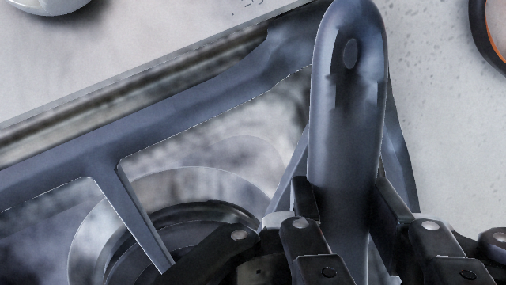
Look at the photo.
the scissors located at [489, 45] relative to the jaws, all three axes please
Use meters. Digits only. Count right and up and forward as positive. (+0.105, +0.054, +0.100)
